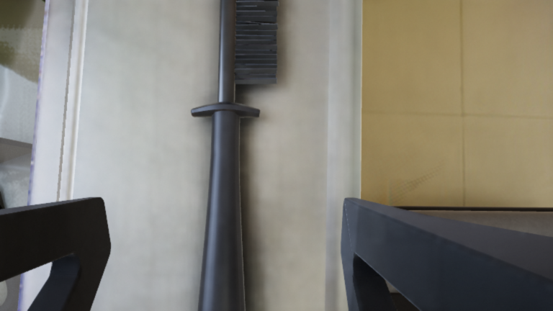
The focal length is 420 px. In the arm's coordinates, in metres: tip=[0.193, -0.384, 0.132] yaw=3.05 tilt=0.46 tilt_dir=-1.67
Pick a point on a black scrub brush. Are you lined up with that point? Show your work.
Black scrub brush: pixel (253, 50)
Where the gripper would land: (238, 216)
Offset right in the picture ≈ 0.005 m
Offset up in the picture ≈ 0.056 m
Picture right, in the arm's axes = (cos(yaw), sin(yaw)) = (cos(3.05), sin(3.05)) = (-0.996, 0.091)
Picture up, in the arm's axes = (-sin(yaw), cos(yaw)) = (-0.091, -0.996)
Move = offset right * picture right + offset up * picture up = 0.005 * (-0.996, 0.091) + 0.056 * (-0.091, -0.996) = (-0.010, -0.055) m
Target = tip + move = (0.193, -0.384) + (-0.010, -0.055) = (0.183, -0.439) m
Length of the move = sqrt((-0.010)^2 + (-0.055)^2) = 0.056 m
Lined up (within 0.02 m)? 0.056 >= 0.02, so no
